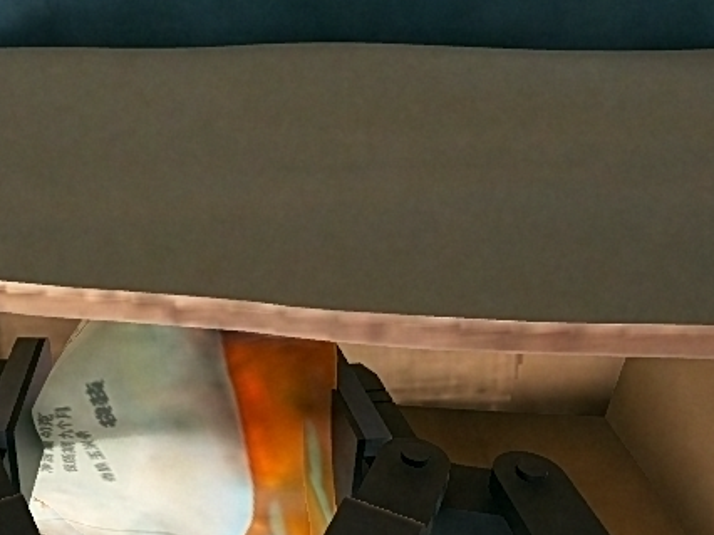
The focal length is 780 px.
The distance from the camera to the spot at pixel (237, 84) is 0.200 m.
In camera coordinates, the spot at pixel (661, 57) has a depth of 0.243 m.
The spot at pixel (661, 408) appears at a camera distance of 0.271 m.
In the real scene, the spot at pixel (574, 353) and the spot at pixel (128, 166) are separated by 0.089 m, point to point.
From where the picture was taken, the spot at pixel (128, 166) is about 0.146 m away.
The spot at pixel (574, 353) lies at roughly 0.096 m from the camera.
